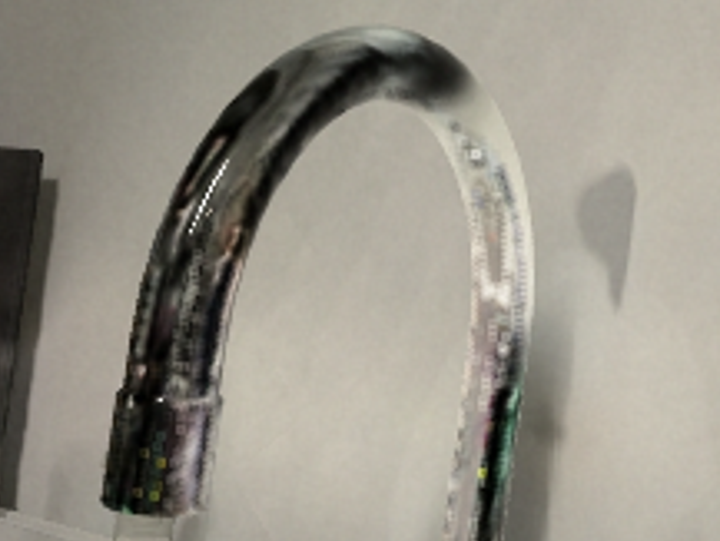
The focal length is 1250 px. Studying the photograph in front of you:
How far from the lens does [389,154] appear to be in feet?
2.349

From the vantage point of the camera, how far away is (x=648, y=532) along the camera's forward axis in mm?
599

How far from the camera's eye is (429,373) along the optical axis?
688 millimetres

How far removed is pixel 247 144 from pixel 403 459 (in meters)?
0.337

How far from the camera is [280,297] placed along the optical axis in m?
0.758

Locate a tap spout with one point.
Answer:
(313, 74)

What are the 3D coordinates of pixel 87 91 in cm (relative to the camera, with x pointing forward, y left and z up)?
(87.6, 17.5, 11.9)

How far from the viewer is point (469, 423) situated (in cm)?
56.0

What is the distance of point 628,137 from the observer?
2.041 ft

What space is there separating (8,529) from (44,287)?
0.157 meters

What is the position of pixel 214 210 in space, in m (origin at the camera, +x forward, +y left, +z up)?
(0.386, 0.042, 0.018)

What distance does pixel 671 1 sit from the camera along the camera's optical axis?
612 mm

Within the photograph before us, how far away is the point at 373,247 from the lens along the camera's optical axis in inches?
28.28
